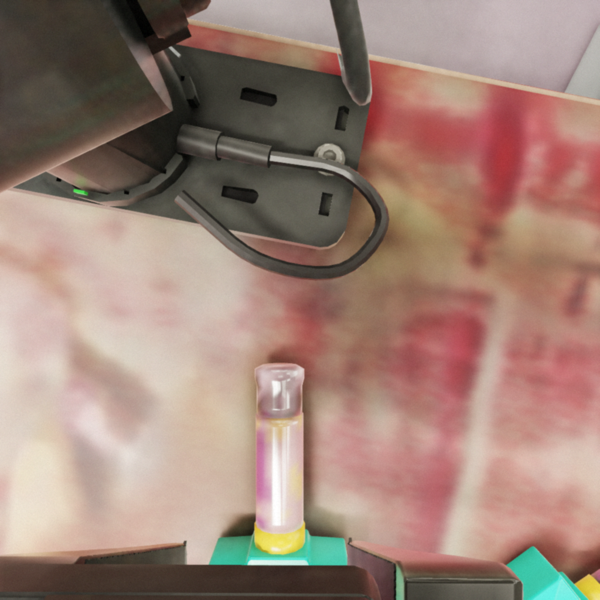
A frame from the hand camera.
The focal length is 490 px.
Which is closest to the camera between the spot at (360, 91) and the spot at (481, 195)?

the spot at (360, 91)

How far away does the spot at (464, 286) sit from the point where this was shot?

0.225m

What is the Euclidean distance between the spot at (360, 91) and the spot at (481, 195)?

0.086m

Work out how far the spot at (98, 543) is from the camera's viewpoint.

0.226m

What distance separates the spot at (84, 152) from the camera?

0.107m

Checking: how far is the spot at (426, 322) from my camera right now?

0.225m

